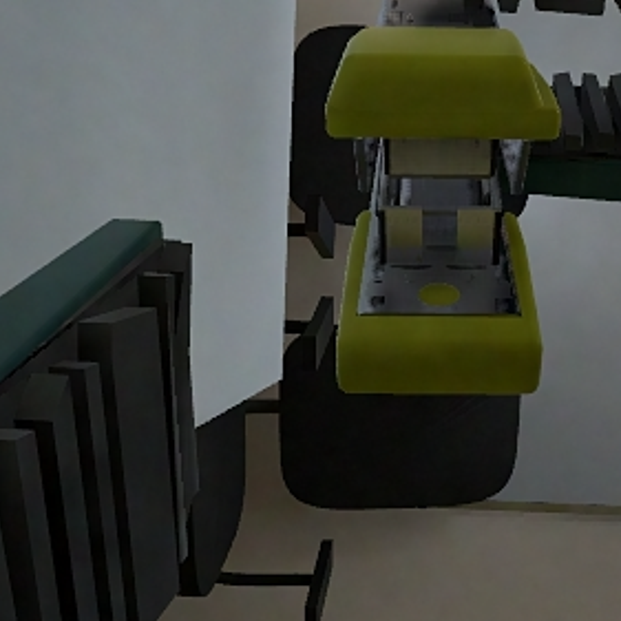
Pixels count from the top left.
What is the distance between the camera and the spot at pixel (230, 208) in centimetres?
86.7
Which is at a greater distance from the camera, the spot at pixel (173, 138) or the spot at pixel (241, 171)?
spot at pixel (241, 171)
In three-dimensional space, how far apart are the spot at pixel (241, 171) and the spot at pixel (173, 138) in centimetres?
22.2
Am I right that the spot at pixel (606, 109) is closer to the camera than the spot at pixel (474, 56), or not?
No
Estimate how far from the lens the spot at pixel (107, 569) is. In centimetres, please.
5.9
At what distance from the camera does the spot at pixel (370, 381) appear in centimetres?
8.4
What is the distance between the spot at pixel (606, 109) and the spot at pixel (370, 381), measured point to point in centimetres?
6.4
